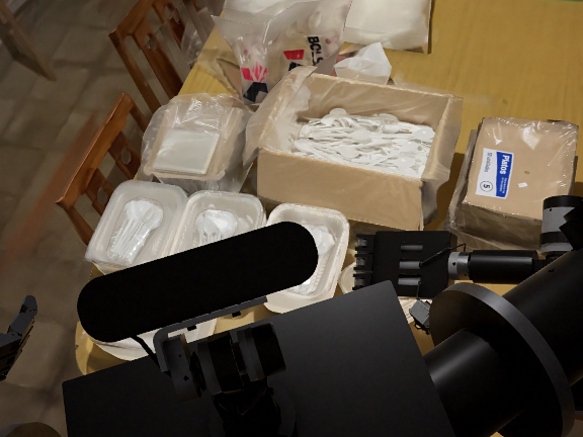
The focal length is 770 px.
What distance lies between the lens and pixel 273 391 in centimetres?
60.2

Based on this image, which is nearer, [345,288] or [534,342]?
[534,342]

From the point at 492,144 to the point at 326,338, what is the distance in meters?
0.83

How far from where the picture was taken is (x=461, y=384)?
0.64 m

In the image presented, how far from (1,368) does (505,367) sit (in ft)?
2.61

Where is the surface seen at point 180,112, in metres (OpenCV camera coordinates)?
(-0.225, -0.215, 1.566)

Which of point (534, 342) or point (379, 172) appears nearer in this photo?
point (534, 342)

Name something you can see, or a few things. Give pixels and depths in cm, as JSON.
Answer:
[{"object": "large cardboard box", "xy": [389, 201], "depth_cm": 133.4}, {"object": "chair", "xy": [142, 25], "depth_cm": 171.4}]

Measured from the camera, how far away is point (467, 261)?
3.624ft

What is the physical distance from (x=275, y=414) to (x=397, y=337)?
4.67 inches

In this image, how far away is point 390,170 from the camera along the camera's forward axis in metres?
1.43

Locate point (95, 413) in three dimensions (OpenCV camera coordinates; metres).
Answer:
(-0.156, 0.155, 0.618)

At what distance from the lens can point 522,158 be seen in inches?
52.57

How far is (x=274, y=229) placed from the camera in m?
0.49

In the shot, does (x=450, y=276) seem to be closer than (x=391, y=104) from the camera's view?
Yes

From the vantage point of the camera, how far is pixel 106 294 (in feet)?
1.59

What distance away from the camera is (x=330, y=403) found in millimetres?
599

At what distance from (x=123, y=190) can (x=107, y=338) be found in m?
1.03
